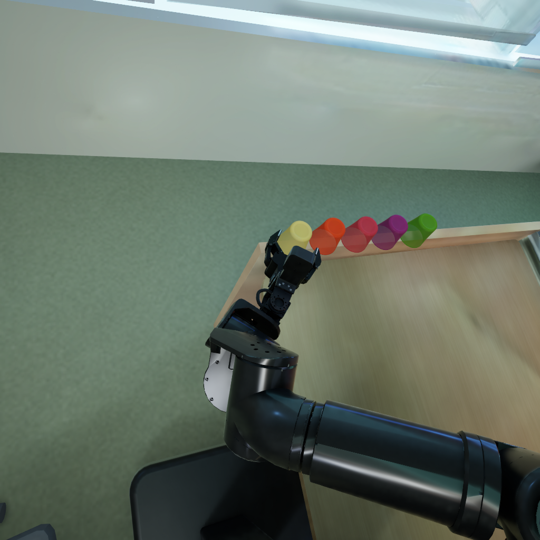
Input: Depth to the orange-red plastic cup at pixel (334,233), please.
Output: 0.977 meters
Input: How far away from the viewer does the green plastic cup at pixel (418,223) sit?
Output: 1.064 meters
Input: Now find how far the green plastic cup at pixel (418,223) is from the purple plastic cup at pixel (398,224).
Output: 0.066 meters
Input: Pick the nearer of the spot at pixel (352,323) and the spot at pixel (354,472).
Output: the spot at pixel (354,472)
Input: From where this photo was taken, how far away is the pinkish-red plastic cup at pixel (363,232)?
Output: 1.001 meters
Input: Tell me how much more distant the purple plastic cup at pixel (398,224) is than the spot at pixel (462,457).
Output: 0.668 meters
